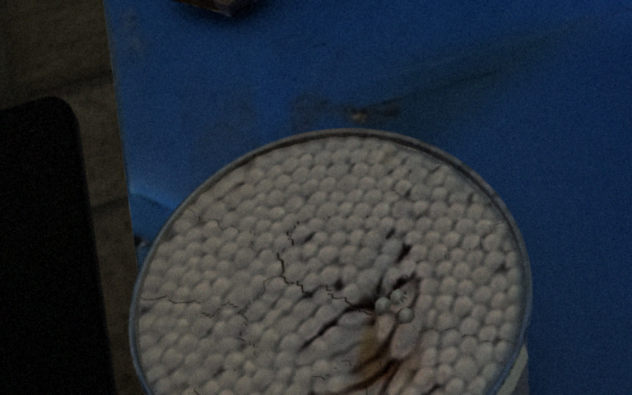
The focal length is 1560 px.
Tell me how far into the scene point (x=266, y=175) sits, measured from the camera.
(A) 61.8 inches
(B) 15.7 inches
(C) 31.2 inches
(D) 7.9 inches
B

How far is point (x=304, y=263) away from point (x=248, y=233)?
(A) 0.7 inches
(B) 1.4 inches
A

distance from camera to point (x=253, y=281)?
(A) 27.7 inches
(B) 51.0 inches
(C) 15.0 inches
(D) 94.1 inches
C

Between point (x=253, y=281) and point (x=503, y=278), what's the distance?
(A) 2.4 inches
(B) 3.9 inches
(C) 6.2 inches
A

Please verify whether the lens is less than 8 inches from point (x=465, y=274).
(A) Yes
(B) No
B

